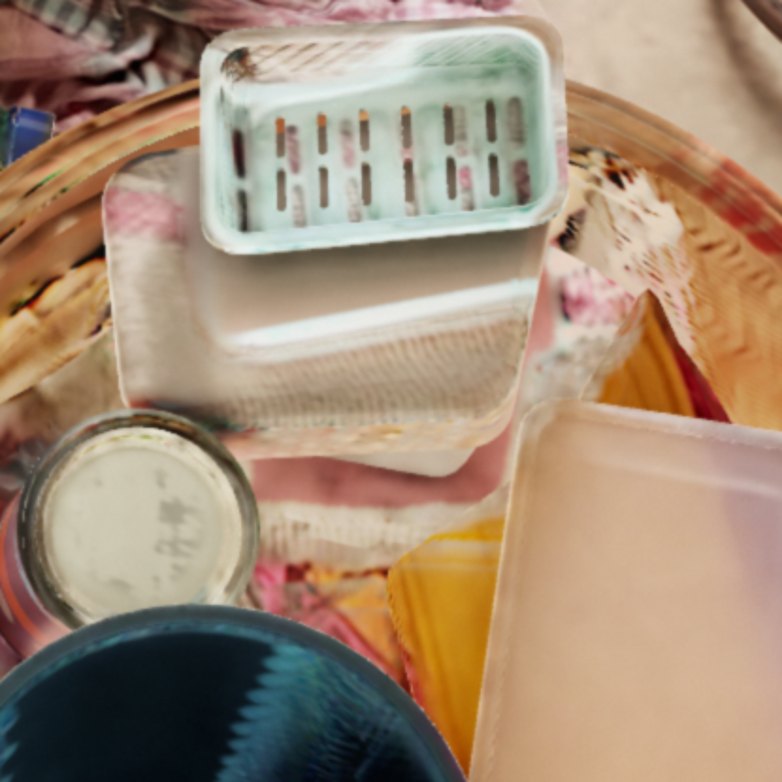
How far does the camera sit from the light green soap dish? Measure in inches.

Roughly 46.6 inches.

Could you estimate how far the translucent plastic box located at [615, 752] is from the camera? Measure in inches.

Roughly 45.0 inches.

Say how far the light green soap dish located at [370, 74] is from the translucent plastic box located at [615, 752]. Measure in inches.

Roughly 11.1 inches.

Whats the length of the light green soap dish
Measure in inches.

Roughly 5.5 inches.

